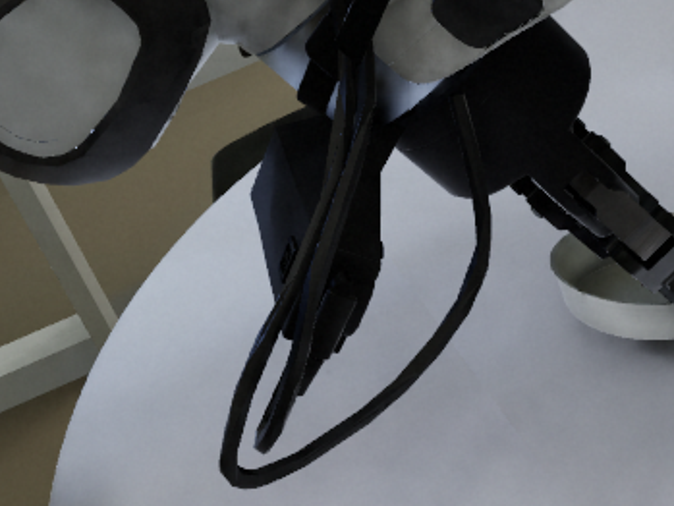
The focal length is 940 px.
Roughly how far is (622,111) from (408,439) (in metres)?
0.325

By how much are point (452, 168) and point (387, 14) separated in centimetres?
7.3

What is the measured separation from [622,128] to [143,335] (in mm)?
349

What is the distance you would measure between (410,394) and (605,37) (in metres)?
0.432

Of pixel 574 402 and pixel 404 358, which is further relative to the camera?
pixel 404 358

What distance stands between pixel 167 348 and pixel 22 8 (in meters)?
0.336

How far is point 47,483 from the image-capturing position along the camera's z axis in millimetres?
1742

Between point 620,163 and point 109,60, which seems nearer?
point 109,60

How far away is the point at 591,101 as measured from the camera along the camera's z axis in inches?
26.90

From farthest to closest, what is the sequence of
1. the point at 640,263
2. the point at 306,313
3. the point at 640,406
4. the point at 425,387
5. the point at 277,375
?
the point at 277,375, the point at 425,387, the point at 640,406, the point at 640,263, the point at 306,313

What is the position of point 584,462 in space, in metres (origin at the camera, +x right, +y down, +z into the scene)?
(0.105, 0.089, 0.400)

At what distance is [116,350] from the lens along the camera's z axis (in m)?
0.608

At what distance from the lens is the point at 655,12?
0.783 metres

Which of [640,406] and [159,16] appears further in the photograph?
[640,406]

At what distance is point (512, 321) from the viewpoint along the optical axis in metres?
0.497

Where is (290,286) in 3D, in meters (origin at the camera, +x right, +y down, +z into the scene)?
(-0.013, 0.009, 0.262)

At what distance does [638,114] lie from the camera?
643mm

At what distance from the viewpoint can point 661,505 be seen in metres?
0.369

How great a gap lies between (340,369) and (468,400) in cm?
8.3

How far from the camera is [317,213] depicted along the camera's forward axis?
0.886 feet

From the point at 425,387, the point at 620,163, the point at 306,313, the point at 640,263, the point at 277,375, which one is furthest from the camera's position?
the point at 277,375

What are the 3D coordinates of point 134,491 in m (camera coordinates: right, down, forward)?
(-0.104, 0.122, 0.482)

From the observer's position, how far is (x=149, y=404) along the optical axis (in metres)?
0.543
